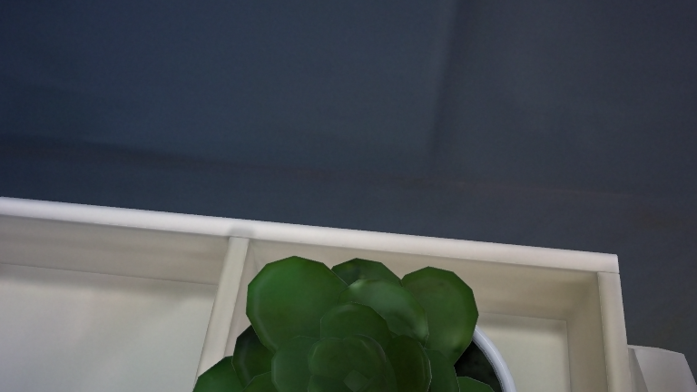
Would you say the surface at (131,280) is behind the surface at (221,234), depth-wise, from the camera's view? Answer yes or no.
yes
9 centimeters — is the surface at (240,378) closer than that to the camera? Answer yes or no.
no
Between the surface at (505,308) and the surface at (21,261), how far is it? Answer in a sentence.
The distance from the surface at (21,261) to the surface at (505,308) is 20 centimeters.
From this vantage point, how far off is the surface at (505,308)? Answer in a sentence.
The camera is separated from the surface at (505,308) by 27 centimeters.
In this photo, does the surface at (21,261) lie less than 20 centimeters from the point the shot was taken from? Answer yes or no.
no
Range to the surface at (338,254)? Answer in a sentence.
The surface at (338,254) appears at a camera distance of 25 centimeters.
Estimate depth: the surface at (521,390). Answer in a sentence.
The z-distance from the camera to the surface at (521,390) is 26 centimeters.
